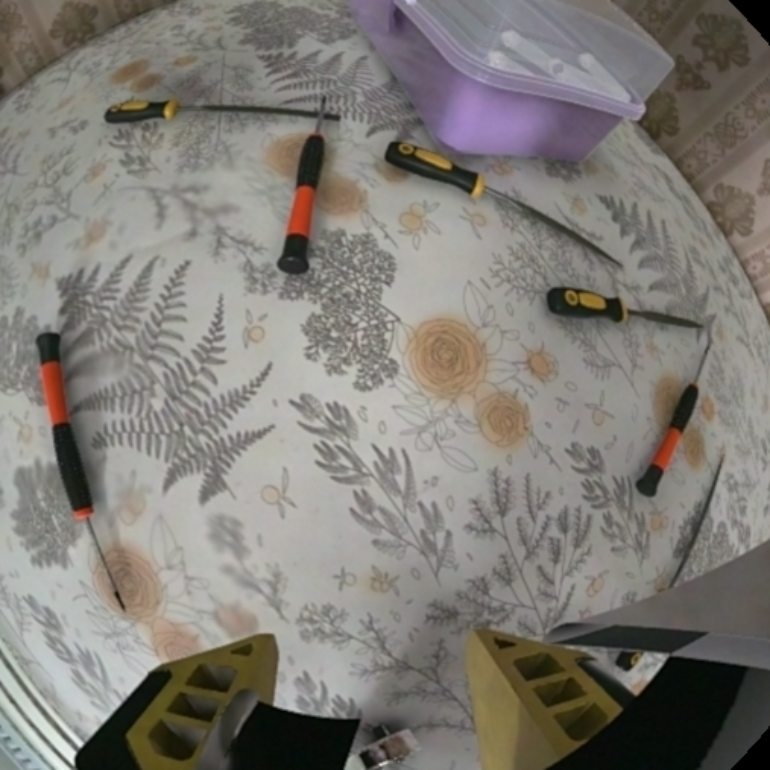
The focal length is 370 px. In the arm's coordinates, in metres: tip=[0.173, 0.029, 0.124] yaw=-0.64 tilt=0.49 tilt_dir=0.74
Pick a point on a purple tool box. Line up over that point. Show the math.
Purple tool box: pixel (544, 90)
Spot straight below the gripper: (354, 583)
Offset right in the picture ≈ 0.093 m
Offset up in the picture ≈ 0.237 m
Picture right, in the arm's axes = (cos(yaw), sin(yaw)) = (cos(-0.64), sin(-0.64)) = (0.802, -0.597)
Picture up, in the arm's axes = (-sin(yaw), cos(yaw)) = (0.597, 0.802)
Move = offset right × picture right + offset up × picture up = 0.093 × (0.802, -0.597) + 0.237 × (0.597, 0.802) = (0.216, 0.135) m
Goal = tip + move = (0.173, 0.029) + (0.216, 0.135) = (0.389, 0.164) m
Distance to move = √(0.216² + 0.135²) = 0.255 m
Lined up to begin with (within 0.02 m)? 0.255 ≥ 0.02, so no
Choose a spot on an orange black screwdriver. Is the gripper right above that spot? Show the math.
Orange black screwdriver: pixel (659, 465)
Spot straight below the gripper: (354, 583)
Offset right in the picture ≈ 0.181 m
Offset up in the picture ≈ 0.044 m
Picture right, in the arm's axes = (cos(yaw), sin(yaw)) = (cos(-0.64), sin(-0.64)) = (0.802, -0.597)
Picture up, in the arm's axes = (-sin(yaw), cos(yaw)) = (0.597, 0.802)
Move = offset right × picture right + offset up × picture up = 0.181 × (0.802, -0.597) + 0.044 × (0.597, 0.802) = (0.171, -0.073) m
Goal = tip + move = (0.173, 0.029) + (0.171, -0.073) = (0.344, -0.044) m
Distance to move = √(0.171² + (-0.073)²) = 0.186 m
Lined up (within 0.02 m)? 0.186 ≥ 0.02, so no
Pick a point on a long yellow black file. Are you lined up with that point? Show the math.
Long yellow black file: pixel (570, 304)
Spot straight below the gripper: (354, 583)
Offset right in the picture ≈ 0.115 m
Offset up in the picture ≈ 0.134 m
Picture right, in the arm's axes = (cos(yaw), sin(yaw)) = (cos(-0.64), sin(-0.64)) = (0.802, -0.597)
Picture up, in the arm's axes = (-sin(yaw), cos(yaw)) = (0.597, 0.802)
Move = offset right × picture right + offset up × picture up = 0.115 × (0.802, -0.597) + 0.134 × (0.597, 0.802) = (0.172, 0.039) m
Goal = tip + move = (0.173, 0.029) + (0.172, 0.039) = (0.345, 0.068) m
Distance to move = √(0.172² + 0.039²) = 0.176 m
Lined up (within 0.02 m)? 0.176 ≥ 0.02, so no
